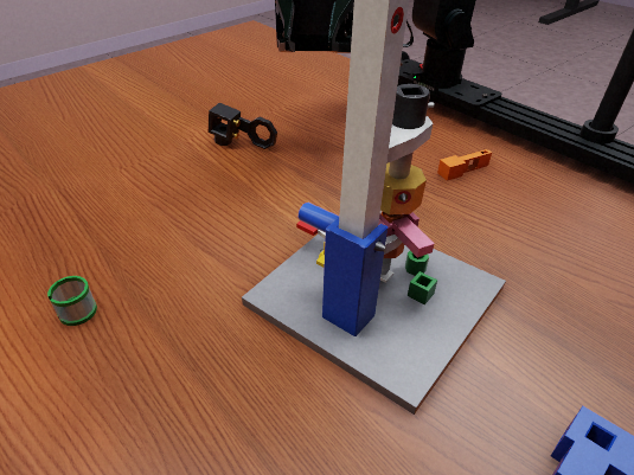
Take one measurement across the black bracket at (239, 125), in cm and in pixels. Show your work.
True size ≈ 10.2 cm
Opposite edges: (208, 123), (274, 128)
Size in the image = √((274 - 208)² + (128 - 123)²) = 66 px
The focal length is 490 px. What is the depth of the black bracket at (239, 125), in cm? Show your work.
Depth = focal length · true size / size in the image = 490 · 10.2 / 66 = 75.7 cm
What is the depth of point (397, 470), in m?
0.383
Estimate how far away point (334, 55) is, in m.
1.039
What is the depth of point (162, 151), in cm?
76.3
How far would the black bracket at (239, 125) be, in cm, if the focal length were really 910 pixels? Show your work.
Depth = focal length · true size / size in the image = 910 · 10.2 / 66 = 140.6 cm
